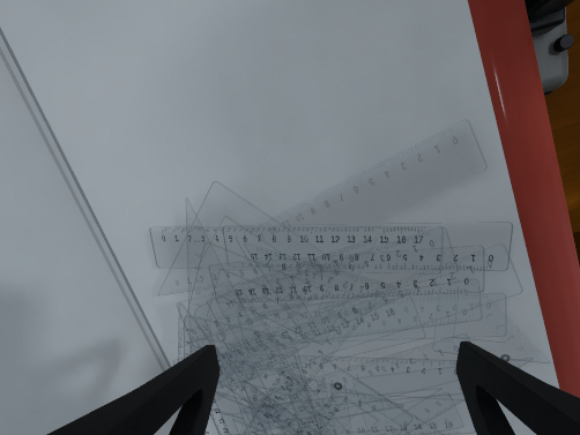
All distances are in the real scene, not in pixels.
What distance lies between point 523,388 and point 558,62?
1.20m

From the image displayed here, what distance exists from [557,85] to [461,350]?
1.18m

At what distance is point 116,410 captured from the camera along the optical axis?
0.07 metres

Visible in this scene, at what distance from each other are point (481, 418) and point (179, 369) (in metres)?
0.09

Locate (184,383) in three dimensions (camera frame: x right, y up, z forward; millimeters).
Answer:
(-29, -50, 89)

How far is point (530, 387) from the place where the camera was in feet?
0.21

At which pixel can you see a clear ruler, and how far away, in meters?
(287,413), 0.198 meters

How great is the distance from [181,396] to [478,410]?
91 millimetres

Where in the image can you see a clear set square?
[251, 297]

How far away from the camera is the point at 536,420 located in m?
0.06

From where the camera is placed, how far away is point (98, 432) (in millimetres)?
62

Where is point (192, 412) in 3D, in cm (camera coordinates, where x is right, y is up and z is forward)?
(-2.9, -6.4, 9.6)

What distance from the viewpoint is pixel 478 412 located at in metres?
0.08

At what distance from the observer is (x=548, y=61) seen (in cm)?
85.2

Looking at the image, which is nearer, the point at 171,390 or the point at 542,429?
the point at 542,429

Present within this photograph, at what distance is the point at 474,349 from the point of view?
8.9cm

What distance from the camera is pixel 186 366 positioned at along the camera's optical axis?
3.62 inches
